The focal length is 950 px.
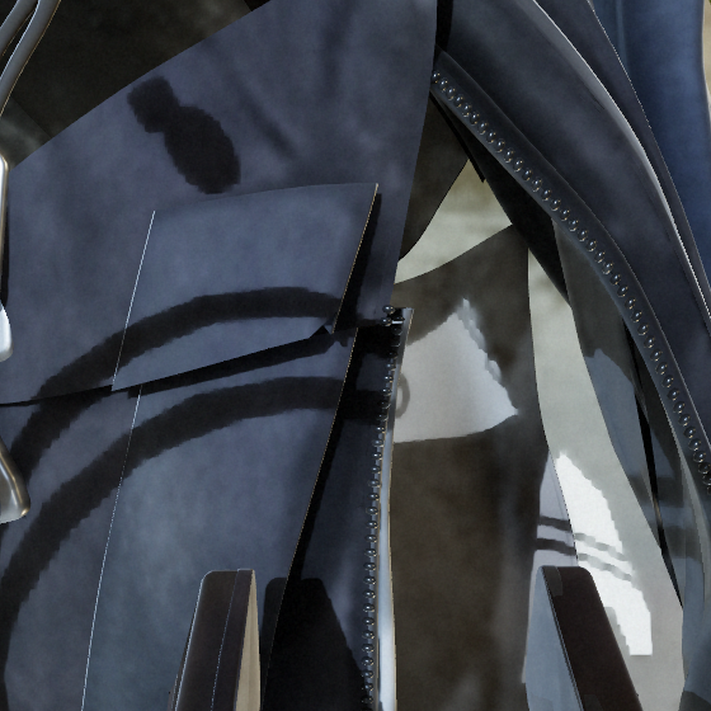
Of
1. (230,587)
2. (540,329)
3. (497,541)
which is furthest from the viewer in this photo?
(540,329)

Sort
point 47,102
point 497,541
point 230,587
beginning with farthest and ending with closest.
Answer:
1. point 497,541
2. point 47,102
3. point 230,587

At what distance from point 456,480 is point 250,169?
29.2 centimetres

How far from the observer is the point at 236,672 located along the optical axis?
101 millimetres

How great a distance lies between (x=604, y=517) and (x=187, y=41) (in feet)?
1.011

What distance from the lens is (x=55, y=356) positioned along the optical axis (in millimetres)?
140

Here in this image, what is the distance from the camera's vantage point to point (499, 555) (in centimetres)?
41.0

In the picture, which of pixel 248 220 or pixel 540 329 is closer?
pixel 248 220

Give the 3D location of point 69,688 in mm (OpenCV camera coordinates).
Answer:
(-45, 53, 150)

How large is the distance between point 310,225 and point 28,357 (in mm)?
46

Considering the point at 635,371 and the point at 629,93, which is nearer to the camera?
the point at 629,93

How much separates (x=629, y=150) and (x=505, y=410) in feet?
1.021

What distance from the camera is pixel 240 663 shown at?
4.02 inches

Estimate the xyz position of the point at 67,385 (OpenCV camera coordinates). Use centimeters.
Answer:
(-4.2, 0.4, 14.0)

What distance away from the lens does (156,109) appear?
0.437 feet

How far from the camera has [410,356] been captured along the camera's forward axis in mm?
412

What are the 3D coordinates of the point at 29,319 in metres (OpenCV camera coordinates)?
(-0.048, -0.005, 0.139)

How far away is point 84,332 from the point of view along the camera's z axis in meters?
0.138

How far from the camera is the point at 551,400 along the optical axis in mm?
512

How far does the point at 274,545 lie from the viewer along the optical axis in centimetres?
14.1

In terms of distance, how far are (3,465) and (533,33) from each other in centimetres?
10.3

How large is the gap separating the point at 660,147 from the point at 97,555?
0.368 feet

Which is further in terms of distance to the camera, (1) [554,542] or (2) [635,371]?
(1) [554,542]
